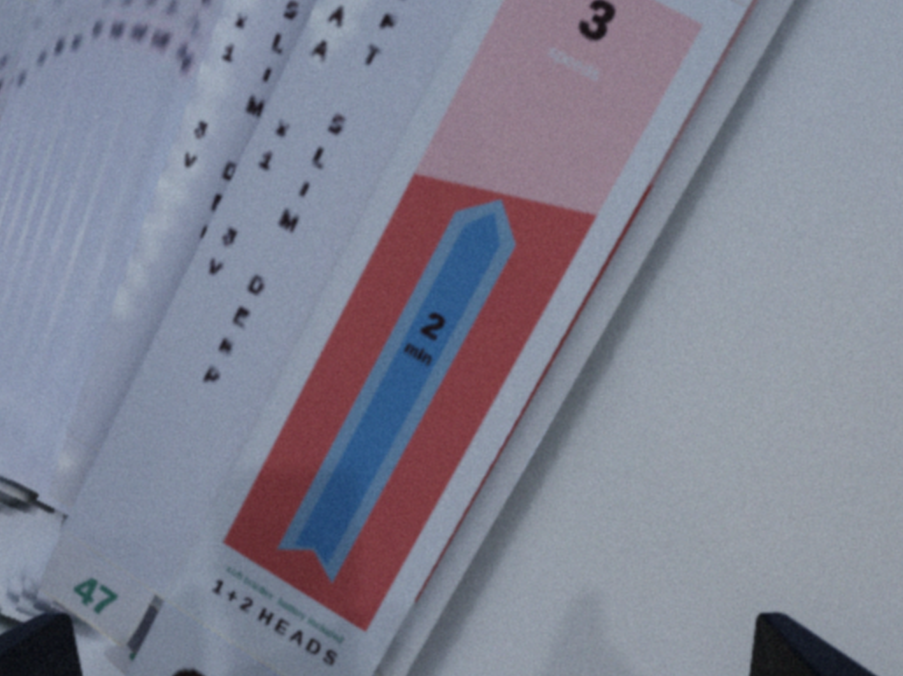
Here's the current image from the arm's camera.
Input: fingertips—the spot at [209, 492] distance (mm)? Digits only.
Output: 103
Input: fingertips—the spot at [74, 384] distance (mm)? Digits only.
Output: 143
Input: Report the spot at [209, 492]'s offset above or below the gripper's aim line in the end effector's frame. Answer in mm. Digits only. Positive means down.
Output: 31
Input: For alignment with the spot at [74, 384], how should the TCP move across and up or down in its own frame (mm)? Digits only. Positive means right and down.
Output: -89, 19
